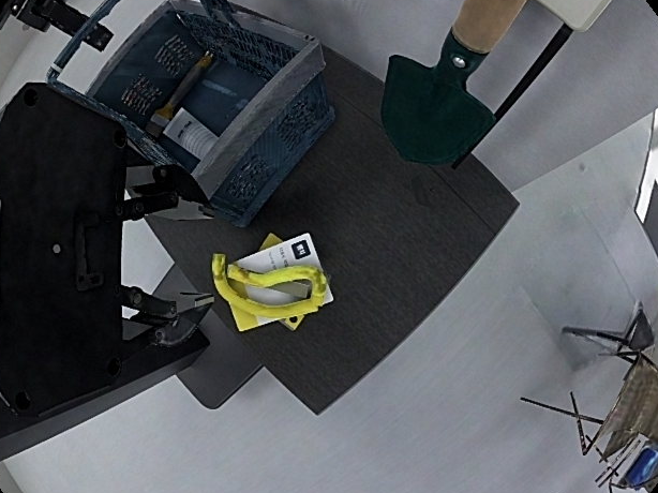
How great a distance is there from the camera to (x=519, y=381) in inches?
41.65

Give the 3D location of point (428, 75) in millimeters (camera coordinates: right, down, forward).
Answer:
(49, -84, 114)

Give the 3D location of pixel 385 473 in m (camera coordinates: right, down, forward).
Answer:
(0.296, 1.178, 1.096)

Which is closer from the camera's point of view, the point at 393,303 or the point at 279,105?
the point at 279,105

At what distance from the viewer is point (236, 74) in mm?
374

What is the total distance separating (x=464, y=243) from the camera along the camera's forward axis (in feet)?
1.08

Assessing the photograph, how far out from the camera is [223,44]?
0.31 meters

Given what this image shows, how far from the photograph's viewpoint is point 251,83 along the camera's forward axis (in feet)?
1.21

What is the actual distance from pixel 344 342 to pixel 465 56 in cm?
32.2

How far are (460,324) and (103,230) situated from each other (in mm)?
1292

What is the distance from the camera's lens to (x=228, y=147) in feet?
0.71

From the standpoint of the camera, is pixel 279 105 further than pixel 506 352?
No

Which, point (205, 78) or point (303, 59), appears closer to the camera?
point (303, 59)

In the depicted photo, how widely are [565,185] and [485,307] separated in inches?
32.04

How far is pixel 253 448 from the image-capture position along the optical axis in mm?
1180

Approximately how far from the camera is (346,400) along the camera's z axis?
3.778 feet

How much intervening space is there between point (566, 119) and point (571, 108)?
1.5cm
